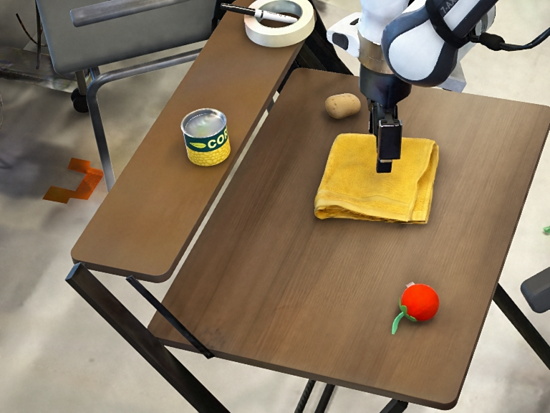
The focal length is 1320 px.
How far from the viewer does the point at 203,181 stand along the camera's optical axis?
1.88 m

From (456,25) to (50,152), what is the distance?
186.0 centimetres

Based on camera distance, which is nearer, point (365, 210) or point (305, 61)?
point (365, 210)

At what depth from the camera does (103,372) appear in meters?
2.74

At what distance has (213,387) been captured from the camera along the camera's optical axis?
2.68 metres

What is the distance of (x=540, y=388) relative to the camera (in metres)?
2.60

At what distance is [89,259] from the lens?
5.871ft

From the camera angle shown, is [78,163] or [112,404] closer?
[112,404]

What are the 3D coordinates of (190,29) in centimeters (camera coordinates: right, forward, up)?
(-17.7, 276.4, 37.0)

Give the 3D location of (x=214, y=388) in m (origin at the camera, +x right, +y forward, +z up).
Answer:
(-0.123, 2.676, -0.370)

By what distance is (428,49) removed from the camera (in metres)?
1.61

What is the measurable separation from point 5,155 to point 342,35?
166.8 cm

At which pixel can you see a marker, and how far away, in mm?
(286, 19), 2122 mm

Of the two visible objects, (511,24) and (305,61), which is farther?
(511,24)

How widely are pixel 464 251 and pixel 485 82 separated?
1.48m

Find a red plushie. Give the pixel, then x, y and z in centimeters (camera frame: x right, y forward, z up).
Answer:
(422, 303), at (20.1, 178.7, -13.2)

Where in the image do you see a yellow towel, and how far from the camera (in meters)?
(354,177), 2.019 meters

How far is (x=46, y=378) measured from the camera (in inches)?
107.78

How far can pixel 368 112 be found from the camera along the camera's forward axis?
215.5cm

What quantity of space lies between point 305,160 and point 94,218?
39.3cm
